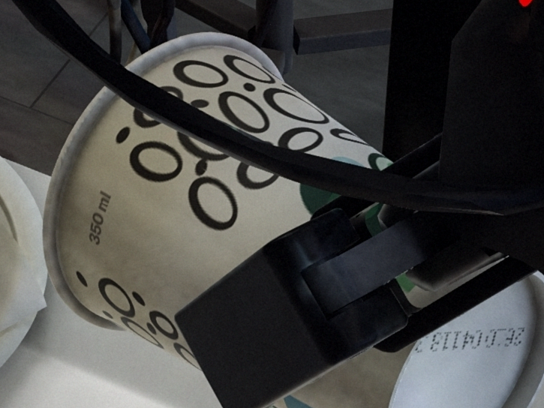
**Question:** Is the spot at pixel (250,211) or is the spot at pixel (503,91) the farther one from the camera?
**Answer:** the spot at pixel (250,211)

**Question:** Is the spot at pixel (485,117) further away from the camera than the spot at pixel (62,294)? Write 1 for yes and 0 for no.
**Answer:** 0

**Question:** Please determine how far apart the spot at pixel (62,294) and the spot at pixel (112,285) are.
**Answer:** 2.5 cm

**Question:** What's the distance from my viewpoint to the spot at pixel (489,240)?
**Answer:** 37.0 cm

